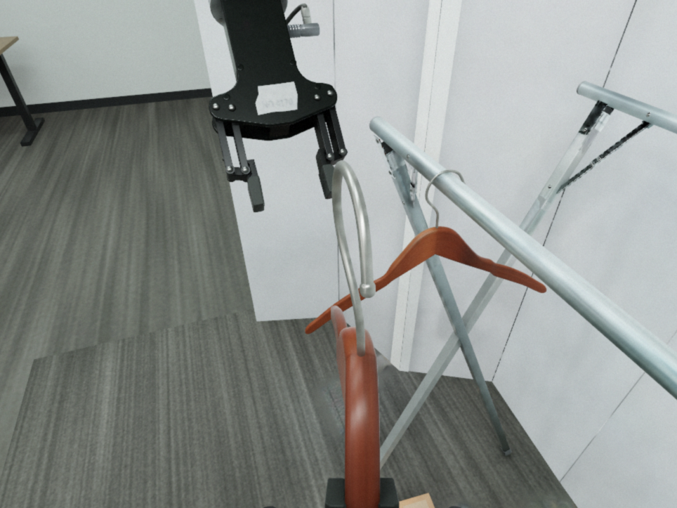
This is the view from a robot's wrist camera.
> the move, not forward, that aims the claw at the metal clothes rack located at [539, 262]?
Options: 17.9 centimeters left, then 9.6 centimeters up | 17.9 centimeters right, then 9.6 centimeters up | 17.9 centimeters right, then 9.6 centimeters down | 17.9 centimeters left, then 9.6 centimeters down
17.9 centimeters right, then 9.6 centimeters up
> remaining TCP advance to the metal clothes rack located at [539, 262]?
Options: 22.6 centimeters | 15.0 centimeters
22.6 centimeters
